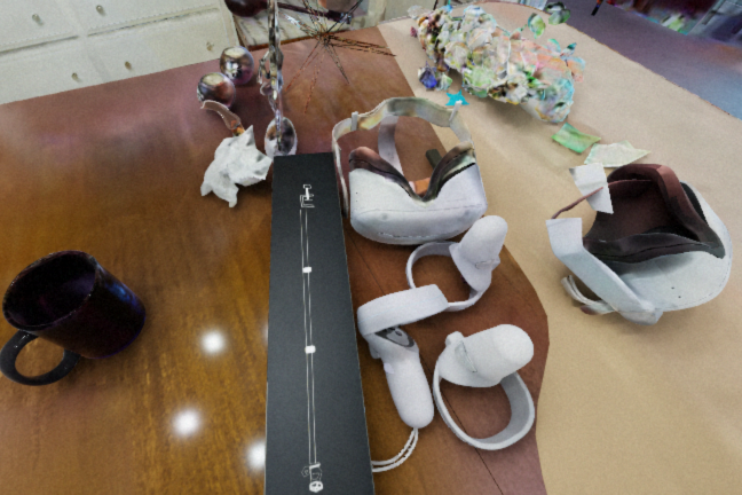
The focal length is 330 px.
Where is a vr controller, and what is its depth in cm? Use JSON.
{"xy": [480, 361], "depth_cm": 28.1}
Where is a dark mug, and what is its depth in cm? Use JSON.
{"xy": [65, 299], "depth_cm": 35.9}
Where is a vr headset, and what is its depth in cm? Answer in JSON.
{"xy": [636, 257], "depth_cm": 31.9}
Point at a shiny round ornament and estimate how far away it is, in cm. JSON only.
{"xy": [237, 70], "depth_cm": 61.6}
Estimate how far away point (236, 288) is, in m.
0.41
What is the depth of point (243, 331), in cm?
37.9
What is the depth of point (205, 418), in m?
0.33
